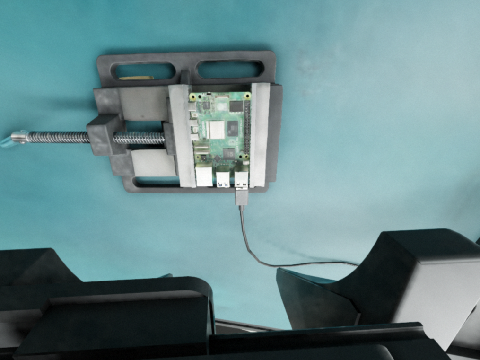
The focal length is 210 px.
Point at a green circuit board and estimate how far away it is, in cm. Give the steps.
Location: (232, 131)
Endpoints: (219, 92), (219, 187)
Span in pixels = 187 - 92 = 95 px
Actual span: about 8.9 cm
Distance from the camera = focal length * actual span / span in pixels = 210 * 8.9 / 95 = 19.7 cm
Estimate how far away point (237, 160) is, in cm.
21.2
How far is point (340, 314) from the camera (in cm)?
7.3
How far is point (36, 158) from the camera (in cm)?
27.7
